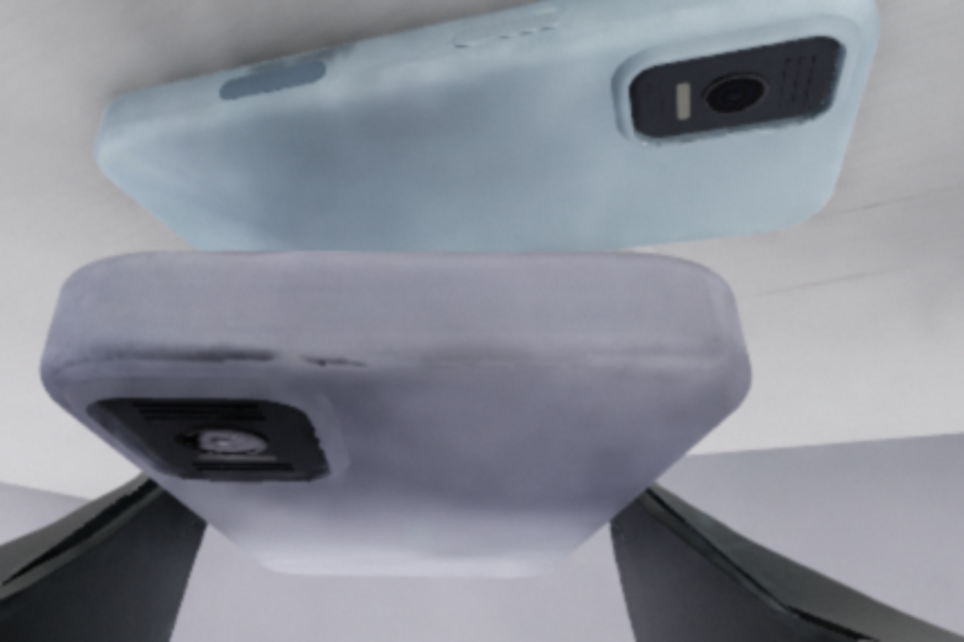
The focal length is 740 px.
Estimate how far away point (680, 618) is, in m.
0.106
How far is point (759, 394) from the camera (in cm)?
31.7
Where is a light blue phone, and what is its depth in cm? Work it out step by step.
Location: (401, 129)
Opposite edges: (165, 224), (870, 68)
Size in pixels = √((870 − 165)² + (224 − 68)²) = 722 px
Real size ≈ 14.8 cm
Distance from the camera = focal length × real size ÷ size in pixels = 740 × 14.8 ÷ 722 = 15.2 cm
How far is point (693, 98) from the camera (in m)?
0.129
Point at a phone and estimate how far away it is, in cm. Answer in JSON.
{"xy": [265, 365], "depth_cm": 6.9}
